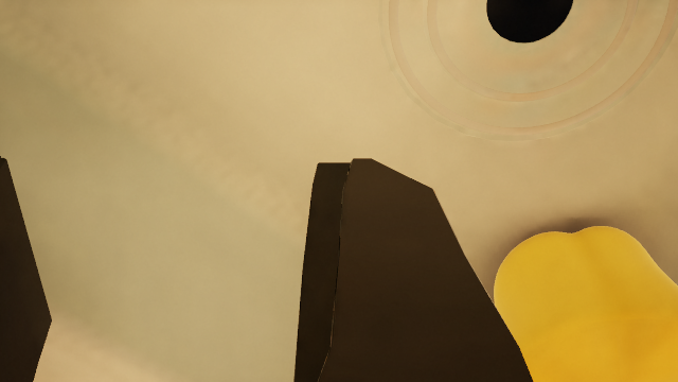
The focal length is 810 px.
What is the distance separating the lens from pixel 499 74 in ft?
0.577

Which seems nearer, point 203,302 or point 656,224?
point 203,302

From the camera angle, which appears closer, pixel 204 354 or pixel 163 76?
pixel 204 354

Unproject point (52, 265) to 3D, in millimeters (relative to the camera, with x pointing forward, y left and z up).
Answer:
(141, 50, -13)

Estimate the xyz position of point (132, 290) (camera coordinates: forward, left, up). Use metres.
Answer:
(0.150, 0.038, -0.018)

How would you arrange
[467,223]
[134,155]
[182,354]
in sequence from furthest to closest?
[467,223]
[134,155]
[182,354]

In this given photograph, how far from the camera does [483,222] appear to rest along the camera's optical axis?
0.196 metres

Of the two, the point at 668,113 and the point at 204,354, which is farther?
the point at 668,113

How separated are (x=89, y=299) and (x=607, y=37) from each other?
4.59 inches

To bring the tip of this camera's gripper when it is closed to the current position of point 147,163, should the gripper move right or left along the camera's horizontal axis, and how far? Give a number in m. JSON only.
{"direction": "left", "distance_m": 0.024}

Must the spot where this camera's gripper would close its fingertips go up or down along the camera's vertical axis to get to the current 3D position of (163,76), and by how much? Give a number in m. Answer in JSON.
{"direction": "up", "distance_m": 0.030}

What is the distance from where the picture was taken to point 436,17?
0.552 ft

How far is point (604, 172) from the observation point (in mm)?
188

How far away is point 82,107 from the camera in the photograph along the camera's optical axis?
16.9cm

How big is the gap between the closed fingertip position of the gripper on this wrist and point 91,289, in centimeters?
6.8

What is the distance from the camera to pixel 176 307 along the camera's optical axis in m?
0.155

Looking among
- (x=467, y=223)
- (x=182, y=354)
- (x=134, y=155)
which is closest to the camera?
(x=182, y=354)

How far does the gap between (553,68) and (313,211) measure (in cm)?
12.0

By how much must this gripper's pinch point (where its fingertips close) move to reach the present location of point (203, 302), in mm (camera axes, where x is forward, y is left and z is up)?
(78, 10, -16)

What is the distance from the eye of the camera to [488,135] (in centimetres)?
18.3

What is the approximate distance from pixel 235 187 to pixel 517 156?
0.065 metres

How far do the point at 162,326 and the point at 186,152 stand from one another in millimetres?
46

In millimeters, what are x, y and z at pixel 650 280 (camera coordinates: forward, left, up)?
(168, -65, -19)

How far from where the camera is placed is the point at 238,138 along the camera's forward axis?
0.182 m

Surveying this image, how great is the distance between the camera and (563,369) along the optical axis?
0.160 metres

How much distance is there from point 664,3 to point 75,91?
0.404ft

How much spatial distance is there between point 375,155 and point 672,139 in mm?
67
